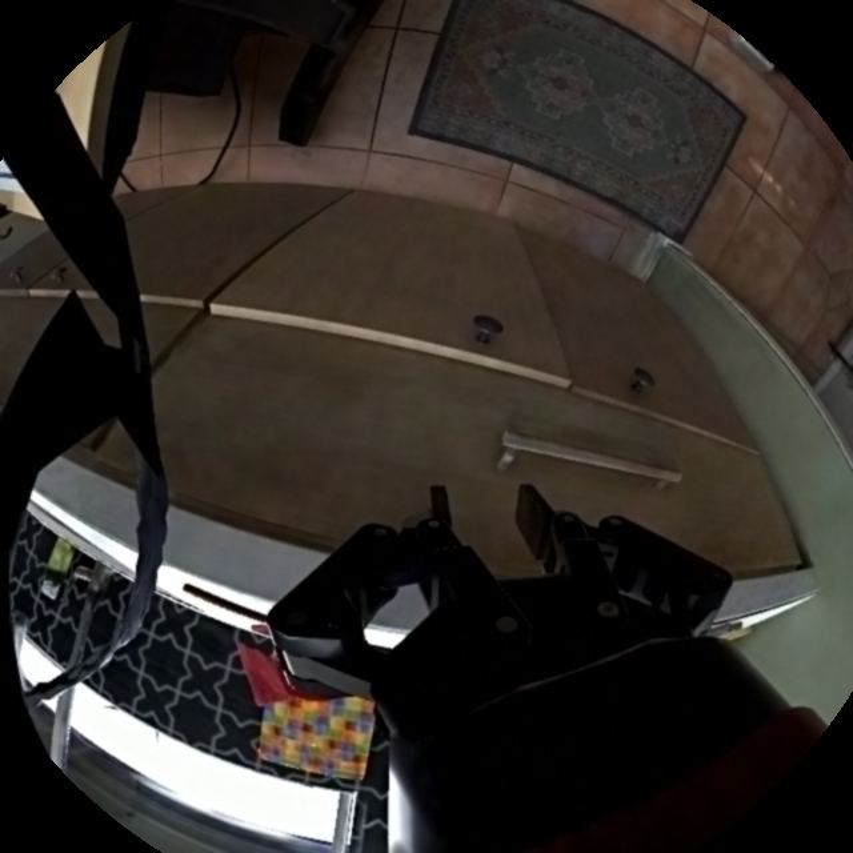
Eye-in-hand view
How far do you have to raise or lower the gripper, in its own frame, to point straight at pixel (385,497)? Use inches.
0.8in down.
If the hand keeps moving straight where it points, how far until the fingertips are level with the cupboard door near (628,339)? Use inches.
12.5in.
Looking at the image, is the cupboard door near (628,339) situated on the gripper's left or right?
Right.
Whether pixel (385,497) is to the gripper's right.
Nope.
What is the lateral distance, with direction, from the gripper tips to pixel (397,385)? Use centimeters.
4.7cm left.
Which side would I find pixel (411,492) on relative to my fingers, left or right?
Left.
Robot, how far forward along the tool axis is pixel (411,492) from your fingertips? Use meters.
0.059m.
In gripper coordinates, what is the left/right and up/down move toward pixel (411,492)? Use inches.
1.4in left, 0.8in down.
